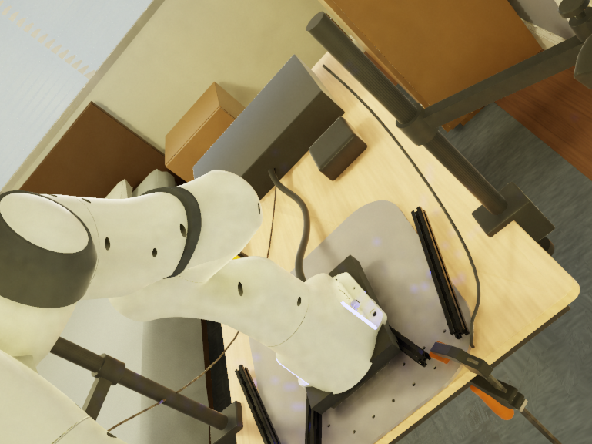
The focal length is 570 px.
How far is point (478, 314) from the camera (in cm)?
80.7
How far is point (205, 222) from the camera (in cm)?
66.6
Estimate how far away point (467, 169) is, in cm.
80.9
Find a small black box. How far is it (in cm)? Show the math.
Position in the image: (331, 146)
Edges: (317, 168), (355, 130)
Size in pixels = sqrt((355 - 317)^2 + (168 - 130)^2) = 54 px
Actual size ≈ 12.1 cm
Distance = focal length * actual size / size in pixels = 570 * 12.1 / 54 = 127.7 cm
